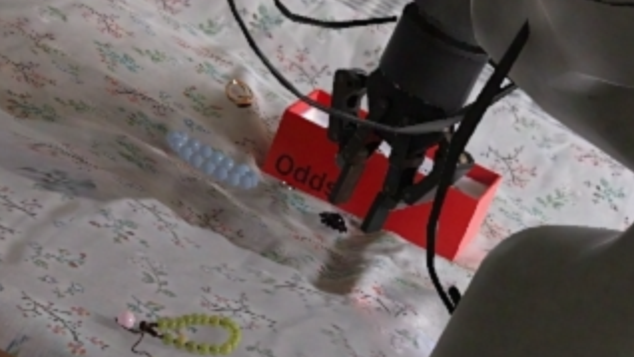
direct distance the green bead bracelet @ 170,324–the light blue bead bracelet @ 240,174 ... 12.9 inches
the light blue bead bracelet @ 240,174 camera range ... 59.2 inches
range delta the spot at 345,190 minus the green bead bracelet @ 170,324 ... 12.1 inches
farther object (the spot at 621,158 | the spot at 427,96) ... the spot at 427,96
